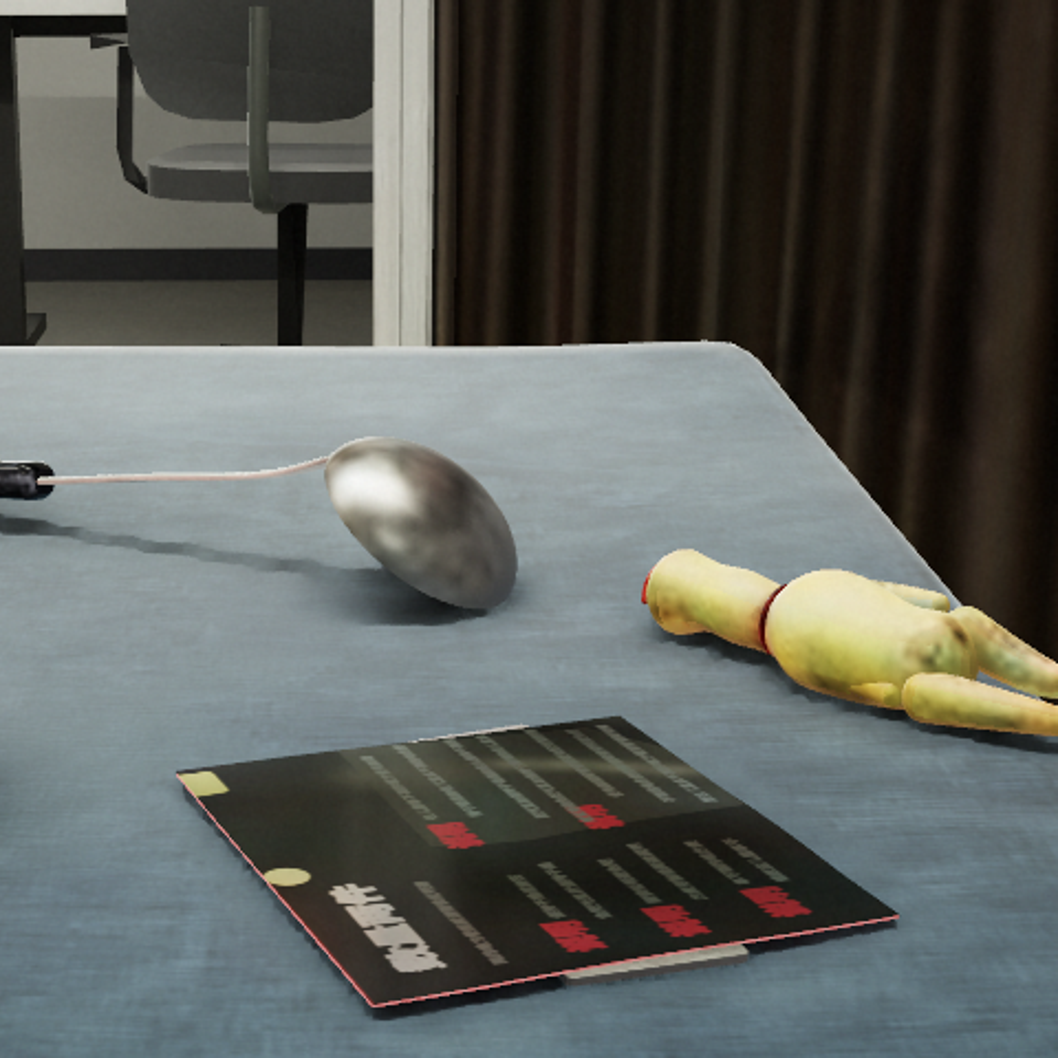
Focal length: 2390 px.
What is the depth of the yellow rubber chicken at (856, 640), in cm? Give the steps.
Actual size ≈ 3.4 cm
Edge pixels: (839, 698), (874, 580)
Size in the image = √((874 − 839)² + (698 − 580)²) = 123 px
Distance from the camera = focal length × actual size ÷ size in the image = 2390 × 3.4 ÷ 123 = 66.1 cm
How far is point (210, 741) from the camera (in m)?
0.615
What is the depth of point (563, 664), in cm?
67.6
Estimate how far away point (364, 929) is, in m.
0.496
